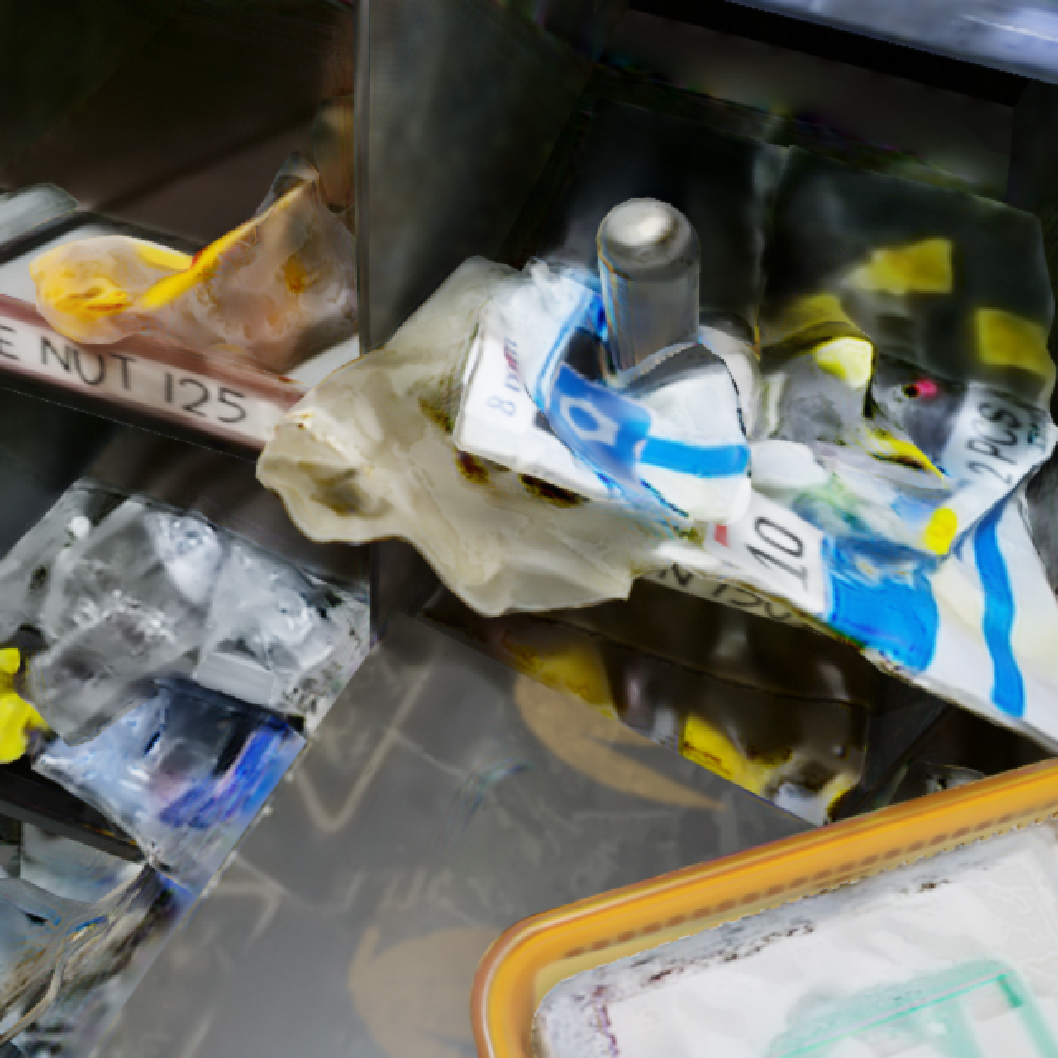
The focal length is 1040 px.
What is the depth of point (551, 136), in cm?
52.4
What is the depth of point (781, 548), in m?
0.33
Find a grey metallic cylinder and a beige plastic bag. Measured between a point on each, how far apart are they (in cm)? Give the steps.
Grey metallic cylinder: pixel (667, 263), depth ≈ 28.4 cm
Beige plastic bag: pixel (347, 455), depth ≈ 30.0 cm
Offset across the image ≈ 10.3 cm
Depth offset = 30.0 − 28.4 = 1.6 cm
Distance = √(offset across the image² + depth offset²) = √(10.3² + 1.6²) = 10.4 cm
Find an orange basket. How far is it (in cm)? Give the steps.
Location: (739, 886)
Opposite edges: (469, 1014), (1000, 772)
Apparent size = √((1000 − 469)² + (1014 − 772)²) = 584 px
True size ≈ 20.5 cm
Distance = focal length × true size / apparent size = 1040 × 20.5 / 584 = 36.5 cm
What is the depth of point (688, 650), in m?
0.53
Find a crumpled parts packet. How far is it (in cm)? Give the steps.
Location: (538, 381)
Opposite edges: (477, 347), (748, 445)
Apparent size = √((748 − 477)² + (445 − 347)²) = 288 px
True size ≈ 8.6 cm
Distance = focal length × true size / apparent size = 1040 × 8.6 / 288 = 31.1 cm
